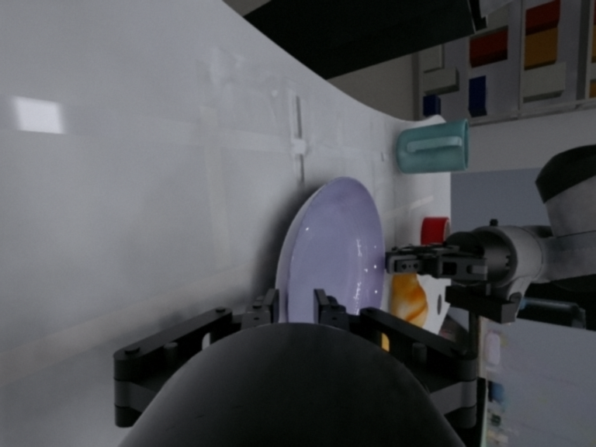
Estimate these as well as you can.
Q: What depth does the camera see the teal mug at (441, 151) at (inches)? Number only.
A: 16.8
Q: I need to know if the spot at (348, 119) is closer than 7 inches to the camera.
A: no
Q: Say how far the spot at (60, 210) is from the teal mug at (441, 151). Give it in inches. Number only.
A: 17.6
